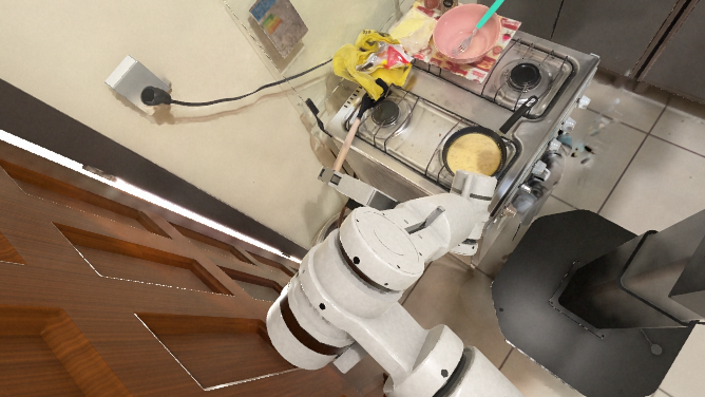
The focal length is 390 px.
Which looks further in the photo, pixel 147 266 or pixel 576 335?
pixel 576 335

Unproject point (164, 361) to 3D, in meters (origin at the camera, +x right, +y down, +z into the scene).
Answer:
(-0.163, 0.141, 0.338)

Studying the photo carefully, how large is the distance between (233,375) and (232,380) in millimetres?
12

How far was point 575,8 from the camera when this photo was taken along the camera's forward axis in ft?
4.643

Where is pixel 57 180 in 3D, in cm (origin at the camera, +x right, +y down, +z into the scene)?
(-44.7, -2.8, 58.8)

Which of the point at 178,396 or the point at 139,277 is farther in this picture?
the point at 139,277

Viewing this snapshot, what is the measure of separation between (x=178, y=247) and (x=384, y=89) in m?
0.632

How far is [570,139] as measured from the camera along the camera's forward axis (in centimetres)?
102.2

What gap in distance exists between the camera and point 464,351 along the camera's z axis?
378 mm

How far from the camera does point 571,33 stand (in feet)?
4.975

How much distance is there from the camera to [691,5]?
117.2cm

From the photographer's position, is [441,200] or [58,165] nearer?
[441,200]

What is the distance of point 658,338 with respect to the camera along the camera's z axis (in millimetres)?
1150

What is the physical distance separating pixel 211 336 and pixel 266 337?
0.411ft

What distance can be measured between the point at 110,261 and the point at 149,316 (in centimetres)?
13.9

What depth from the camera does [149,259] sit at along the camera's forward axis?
22.81 inches

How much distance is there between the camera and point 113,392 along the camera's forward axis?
0.274 meters
